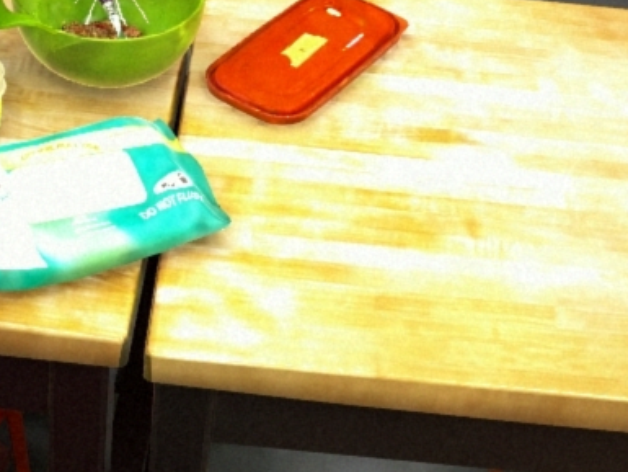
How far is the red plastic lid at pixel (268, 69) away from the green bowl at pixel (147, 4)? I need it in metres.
0.15

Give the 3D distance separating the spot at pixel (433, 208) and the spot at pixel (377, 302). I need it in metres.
0.14

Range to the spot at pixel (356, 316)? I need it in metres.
1.25

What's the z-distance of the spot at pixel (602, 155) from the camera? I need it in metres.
1.46

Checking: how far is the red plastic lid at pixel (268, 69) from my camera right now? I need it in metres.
1.48

